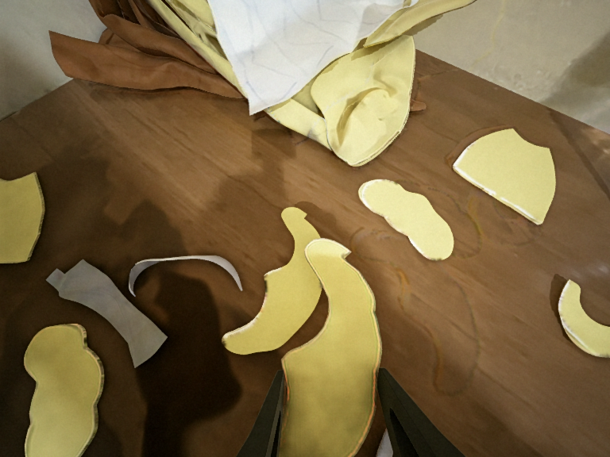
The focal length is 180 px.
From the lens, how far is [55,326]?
5.97 inches

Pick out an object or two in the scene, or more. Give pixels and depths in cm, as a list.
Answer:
- long curled white offcut [219,261]: 16.6 cm
- yellow crescent cutout [568,309]: 15.5 cm
- long curved yellow cutout [292,292]: 16.1 cm
- white paper strip [106,302]: 15.4 cm
- bell shaped cutout [524,185]: 19.3 cm
- cloud shaped cutout [386,196]: 18.9 cm

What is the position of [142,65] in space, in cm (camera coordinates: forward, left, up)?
(22.2, 19.9, 20.0)

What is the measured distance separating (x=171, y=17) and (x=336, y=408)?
34.2cm

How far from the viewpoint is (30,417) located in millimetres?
134

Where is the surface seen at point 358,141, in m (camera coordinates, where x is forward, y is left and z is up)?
(0.181, -0.054, 0.087)

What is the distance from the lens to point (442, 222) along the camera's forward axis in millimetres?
181

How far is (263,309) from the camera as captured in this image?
0.157 m

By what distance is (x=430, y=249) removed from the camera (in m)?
0.172

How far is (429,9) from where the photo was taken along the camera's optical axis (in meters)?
0.158

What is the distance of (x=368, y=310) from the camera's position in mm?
108

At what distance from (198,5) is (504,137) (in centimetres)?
34.2

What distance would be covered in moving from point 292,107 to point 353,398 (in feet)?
0.810

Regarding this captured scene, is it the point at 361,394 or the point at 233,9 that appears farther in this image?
the point at 233,9

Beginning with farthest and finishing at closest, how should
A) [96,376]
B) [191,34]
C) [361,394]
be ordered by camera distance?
1. [191,34]
2. [96,376]
3. [361,394]

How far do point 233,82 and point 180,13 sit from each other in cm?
7.6

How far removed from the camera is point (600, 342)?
0.486ft

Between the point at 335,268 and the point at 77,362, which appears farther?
the point at 77,362
